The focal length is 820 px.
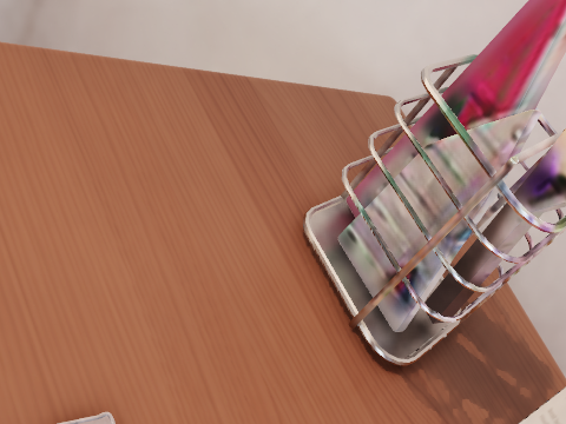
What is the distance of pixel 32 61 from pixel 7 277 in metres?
0.130

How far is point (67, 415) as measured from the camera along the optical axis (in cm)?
28.2

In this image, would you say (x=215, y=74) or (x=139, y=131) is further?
(x=215, y=74)

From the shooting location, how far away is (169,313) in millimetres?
335

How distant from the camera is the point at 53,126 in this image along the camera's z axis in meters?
0.372

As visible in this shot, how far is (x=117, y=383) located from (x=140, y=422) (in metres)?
0.017

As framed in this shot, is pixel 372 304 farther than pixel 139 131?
No

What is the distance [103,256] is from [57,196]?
0.109 feet

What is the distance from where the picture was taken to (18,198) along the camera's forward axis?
1.095ft

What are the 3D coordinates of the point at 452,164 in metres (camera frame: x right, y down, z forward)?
(0.075, -0.021, 0.362)

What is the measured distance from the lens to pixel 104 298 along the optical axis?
0.323 metres

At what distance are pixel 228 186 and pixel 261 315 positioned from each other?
7.6 cm

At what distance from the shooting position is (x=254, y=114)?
1.517ft

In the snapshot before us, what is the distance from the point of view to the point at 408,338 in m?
0.395

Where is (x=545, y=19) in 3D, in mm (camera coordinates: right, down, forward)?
(113, -83, 350)

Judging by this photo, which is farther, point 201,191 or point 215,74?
point 215,74

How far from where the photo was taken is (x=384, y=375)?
0.377 meters
